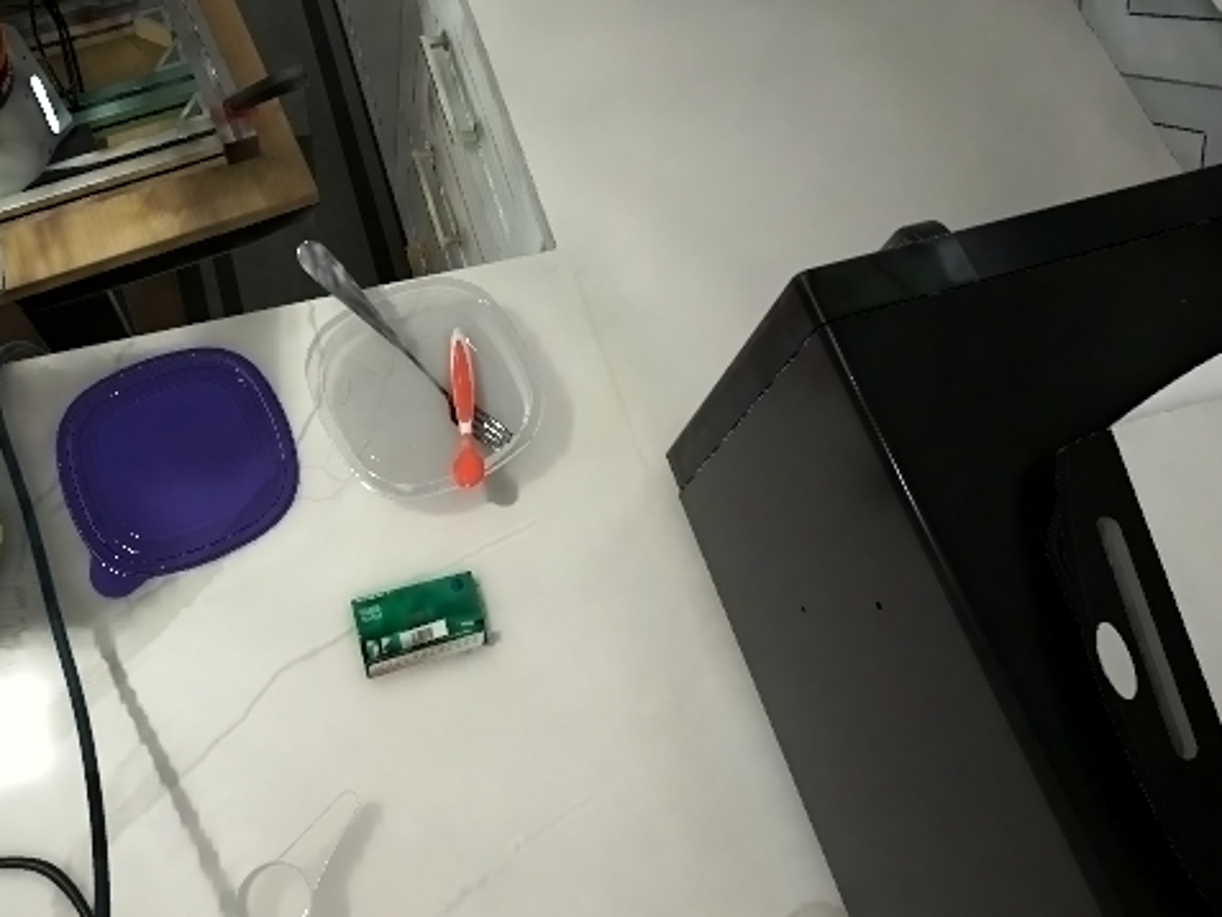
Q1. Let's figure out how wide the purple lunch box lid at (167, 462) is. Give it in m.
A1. 0.174 m

